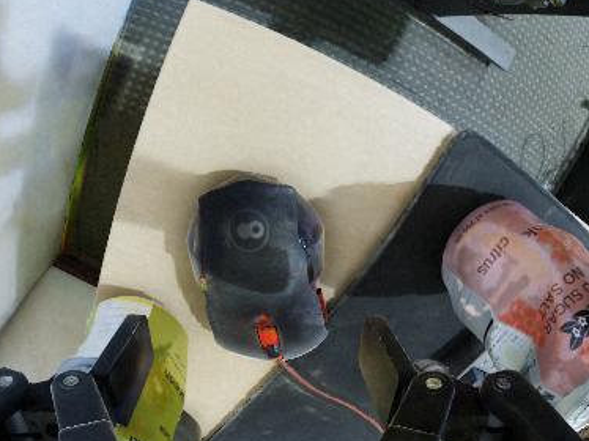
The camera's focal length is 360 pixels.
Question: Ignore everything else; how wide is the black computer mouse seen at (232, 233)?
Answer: 2.5 inches, roughly.

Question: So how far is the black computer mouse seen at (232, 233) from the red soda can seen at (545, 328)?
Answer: The distance is about 5.5 inches.

